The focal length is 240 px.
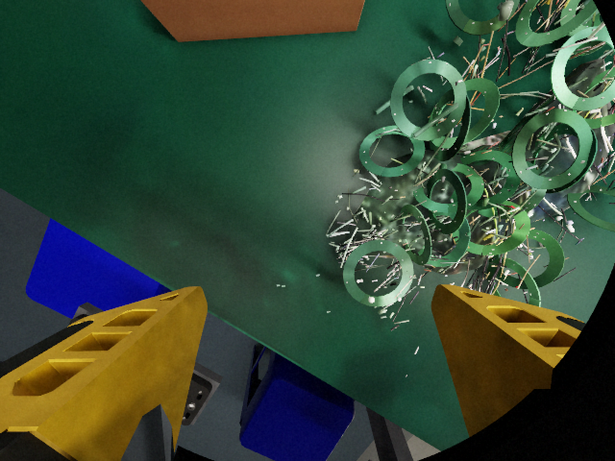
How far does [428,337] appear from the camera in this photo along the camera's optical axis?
0.32 metres

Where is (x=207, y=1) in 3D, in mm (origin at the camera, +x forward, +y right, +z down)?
(211, -89, -202)

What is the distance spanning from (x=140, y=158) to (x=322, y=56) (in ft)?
0.80

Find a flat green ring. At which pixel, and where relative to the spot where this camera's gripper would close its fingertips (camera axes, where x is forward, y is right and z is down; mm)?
(349, 278), offset (130, 36, 20)

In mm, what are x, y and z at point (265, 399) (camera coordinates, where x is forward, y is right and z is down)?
(674, -118, 477)

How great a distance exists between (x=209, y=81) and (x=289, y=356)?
35.9cm

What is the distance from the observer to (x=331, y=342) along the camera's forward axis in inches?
12.70

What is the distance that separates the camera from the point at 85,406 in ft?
0.15

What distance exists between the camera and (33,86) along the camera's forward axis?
27.6 centimetres

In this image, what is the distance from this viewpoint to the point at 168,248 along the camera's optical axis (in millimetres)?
305

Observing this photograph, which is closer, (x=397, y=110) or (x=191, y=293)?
(x=191, y=293)

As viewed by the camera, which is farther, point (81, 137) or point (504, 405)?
point (81, 137)

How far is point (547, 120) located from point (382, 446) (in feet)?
1.84

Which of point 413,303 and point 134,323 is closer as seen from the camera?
point 134,323

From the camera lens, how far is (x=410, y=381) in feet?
1.08

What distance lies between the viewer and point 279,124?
278 mm

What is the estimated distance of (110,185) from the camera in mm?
293

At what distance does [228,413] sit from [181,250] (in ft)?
4.29
